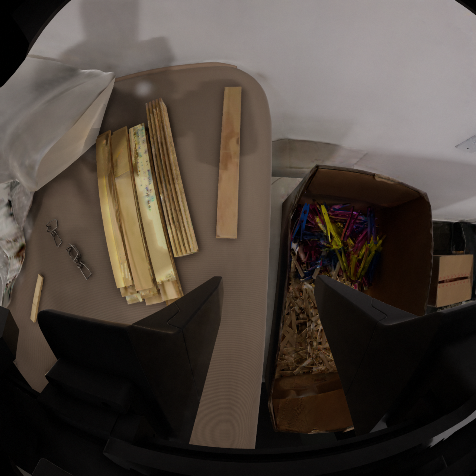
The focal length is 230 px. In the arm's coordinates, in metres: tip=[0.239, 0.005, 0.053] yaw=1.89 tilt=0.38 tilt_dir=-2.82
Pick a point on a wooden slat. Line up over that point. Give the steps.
Wooden slat: pixel (230, 186)
Where the gripper would land: (260, 270)
Offset right in the image ~ -0.027 m
Offset up in the image ~ 0.078 m
Image right, in the arm's axes = (cos(yaw), sin(yaw)) = (cos(1.89), sin(1.89)) = (-0.314, 0.949)
Image up, in the arm's axes = (-sin(yaw), cos(yaw)) = (-0.949, -0.314)
Move = offset right * image right + offset up * image up = -0.027 * (-0.314, 0.949) + 0.078 * (-0.949, -0.314) = (-0.066, -0.050) m
Target = tip + move = (0.239, 0.005) + (-0.066, -0.050) = (0.173, -0.045) m
Length of the move = sqrt((-0.066)**2 + (-0.050)**2) = 0.083 m
Already lined up (within 0.02 m)? 0.083 >= 0.02, so no
